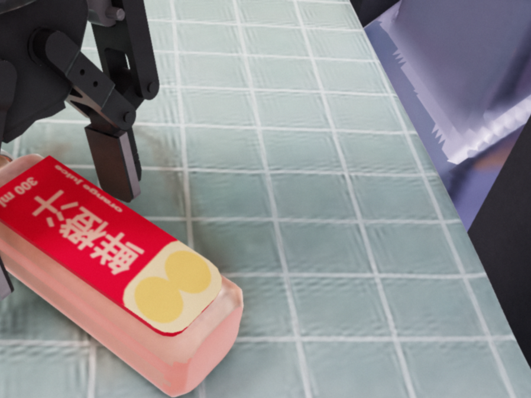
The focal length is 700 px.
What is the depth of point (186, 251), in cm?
30.0
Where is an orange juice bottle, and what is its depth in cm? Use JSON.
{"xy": [126, 295], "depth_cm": 28.1}
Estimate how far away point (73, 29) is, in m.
0.28
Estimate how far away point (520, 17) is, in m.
0.61
